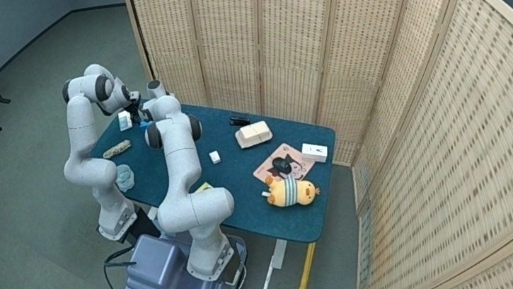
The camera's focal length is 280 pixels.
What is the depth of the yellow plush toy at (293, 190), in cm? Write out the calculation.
Physical span ≈ 22.4 cm
Edge pixels: (268, 190), (317, 190)
Span in the image = 317 − 268 = 49 px
Distance = focal length × physical span / span in the image = 280 × 22.4 / 49 = 128.0 cm
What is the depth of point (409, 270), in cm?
97.0
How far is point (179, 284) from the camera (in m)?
1.111
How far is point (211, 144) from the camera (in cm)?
151.8
